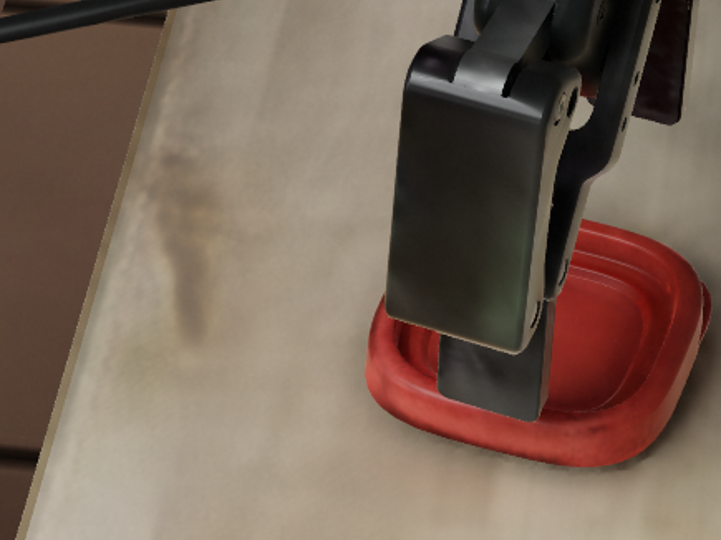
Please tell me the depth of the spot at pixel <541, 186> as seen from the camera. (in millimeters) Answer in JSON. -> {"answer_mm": 669}
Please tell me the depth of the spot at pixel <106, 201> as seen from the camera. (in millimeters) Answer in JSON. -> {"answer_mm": 2125}
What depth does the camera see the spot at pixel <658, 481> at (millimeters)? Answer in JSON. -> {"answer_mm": 772}
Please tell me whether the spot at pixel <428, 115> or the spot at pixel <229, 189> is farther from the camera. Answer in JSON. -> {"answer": "spot at pixel <229, 189>"}
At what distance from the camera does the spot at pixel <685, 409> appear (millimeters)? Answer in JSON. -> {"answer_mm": 786}
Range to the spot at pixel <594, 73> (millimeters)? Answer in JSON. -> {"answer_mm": 703}
